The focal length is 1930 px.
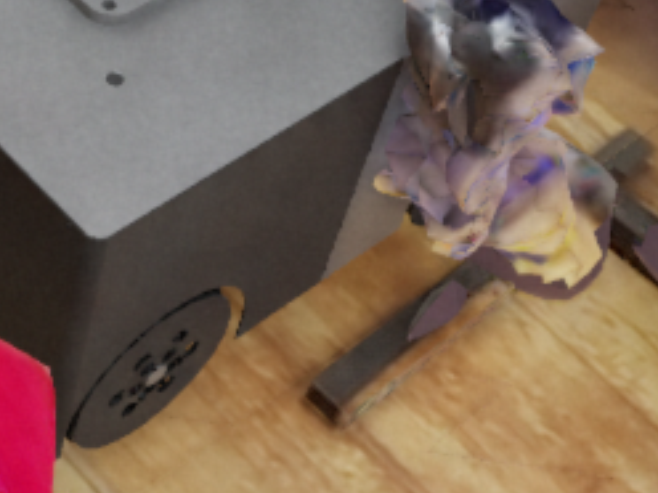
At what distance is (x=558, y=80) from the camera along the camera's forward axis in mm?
1158

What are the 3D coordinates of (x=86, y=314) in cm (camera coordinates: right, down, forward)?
(-14.1, 3.9, 112.1)

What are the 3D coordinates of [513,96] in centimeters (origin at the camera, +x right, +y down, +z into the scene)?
(11.0, -9.0, 116.2)

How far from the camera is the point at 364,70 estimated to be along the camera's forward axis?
1.19 meters

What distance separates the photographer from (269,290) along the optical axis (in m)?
1.32

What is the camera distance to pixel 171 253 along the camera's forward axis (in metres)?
1.15

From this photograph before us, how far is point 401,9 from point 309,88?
0.10 m

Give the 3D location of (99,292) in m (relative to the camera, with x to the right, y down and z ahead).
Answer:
(-0.132, 0.027, 1.110)

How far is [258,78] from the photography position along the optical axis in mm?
1166

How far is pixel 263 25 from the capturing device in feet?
3.92

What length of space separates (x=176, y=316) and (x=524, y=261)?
314 millimetres

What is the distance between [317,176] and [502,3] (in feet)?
0.55

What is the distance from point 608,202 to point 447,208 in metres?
0.22

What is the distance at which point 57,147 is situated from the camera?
1.10 meters

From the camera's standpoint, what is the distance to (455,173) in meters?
1.21

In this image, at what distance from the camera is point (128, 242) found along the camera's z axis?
1090mm
